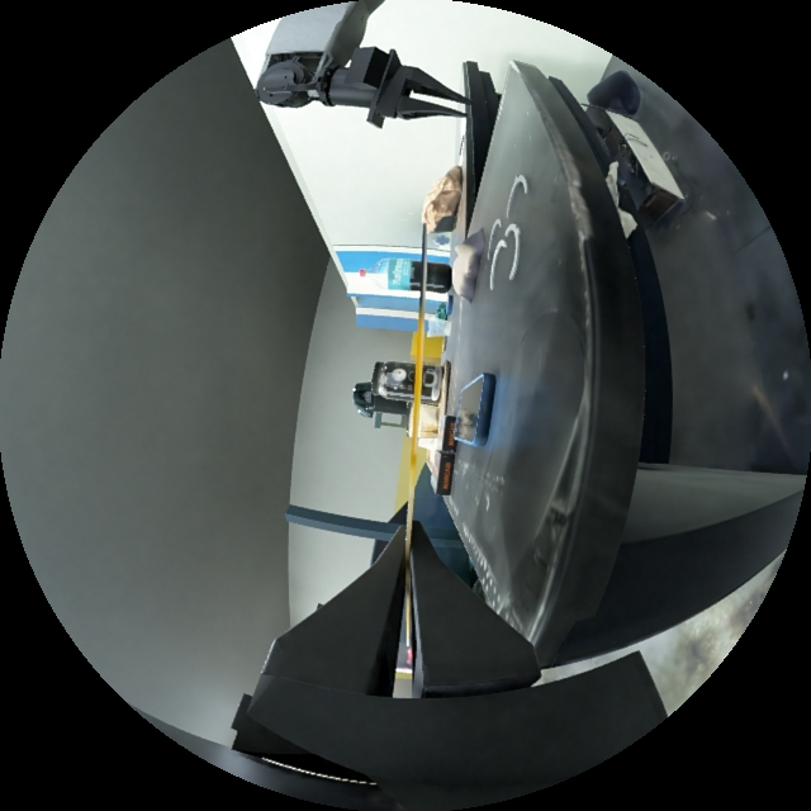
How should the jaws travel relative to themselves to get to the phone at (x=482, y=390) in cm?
right 6.9, up 1.1 and forward 19.1

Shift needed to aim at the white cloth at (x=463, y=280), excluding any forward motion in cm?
right 7.9 and up 15.2

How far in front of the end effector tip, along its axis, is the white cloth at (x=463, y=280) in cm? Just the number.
40.1

